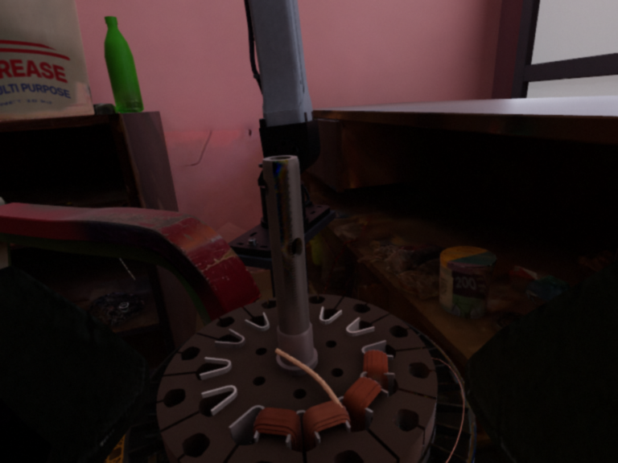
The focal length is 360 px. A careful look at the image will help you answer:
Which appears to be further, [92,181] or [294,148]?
[92,181]

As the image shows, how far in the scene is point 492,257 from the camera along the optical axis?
1.939ft

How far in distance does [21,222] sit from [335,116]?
28.10 inches

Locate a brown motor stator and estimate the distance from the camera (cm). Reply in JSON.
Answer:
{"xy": [298, 390], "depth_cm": 15.7}

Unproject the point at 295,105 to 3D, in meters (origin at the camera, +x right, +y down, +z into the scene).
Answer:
(-0.016, -0.153, 0.433)

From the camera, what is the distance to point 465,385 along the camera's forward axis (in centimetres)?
9.7

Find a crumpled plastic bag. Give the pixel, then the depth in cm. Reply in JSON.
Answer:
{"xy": [403, 258], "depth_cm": 73.0}

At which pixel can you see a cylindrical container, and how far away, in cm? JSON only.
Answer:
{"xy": [474, 299], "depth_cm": 58.3}

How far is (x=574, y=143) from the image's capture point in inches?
30.58

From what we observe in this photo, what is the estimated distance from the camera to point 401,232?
3.263 feet

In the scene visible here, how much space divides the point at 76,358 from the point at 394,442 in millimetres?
110

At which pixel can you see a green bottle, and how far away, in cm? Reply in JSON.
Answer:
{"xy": [126, 67], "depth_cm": 99.6}

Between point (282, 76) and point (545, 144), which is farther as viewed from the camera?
point (545, 144)

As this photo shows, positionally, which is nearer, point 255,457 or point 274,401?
point 255,457

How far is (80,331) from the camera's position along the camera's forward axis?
0.070 m

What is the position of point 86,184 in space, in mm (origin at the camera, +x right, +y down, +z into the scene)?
(-789, -167, 1265)

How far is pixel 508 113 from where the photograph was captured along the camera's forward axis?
382mm

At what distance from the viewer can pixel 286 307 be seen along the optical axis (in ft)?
0.510

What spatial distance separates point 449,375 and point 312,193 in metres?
1.324

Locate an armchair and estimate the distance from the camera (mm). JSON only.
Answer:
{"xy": [101, 235], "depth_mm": 342}

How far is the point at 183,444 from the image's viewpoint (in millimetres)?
136

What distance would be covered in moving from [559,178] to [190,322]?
1156 millimetres
